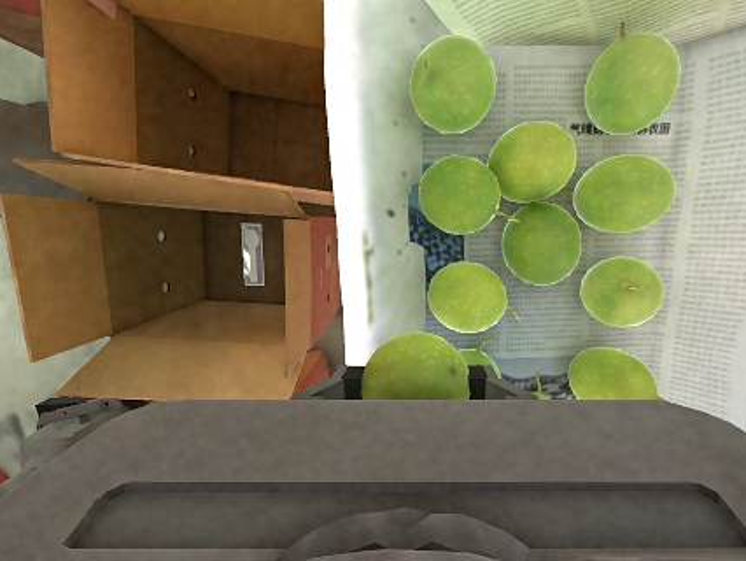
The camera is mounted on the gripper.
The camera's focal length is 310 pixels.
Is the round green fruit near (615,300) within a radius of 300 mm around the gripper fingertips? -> Yes.
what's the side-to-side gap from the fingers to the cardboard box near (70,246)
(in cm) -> 39 cm left.
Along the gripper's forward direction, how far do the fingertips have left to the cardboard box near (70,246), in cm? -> 19 cm.
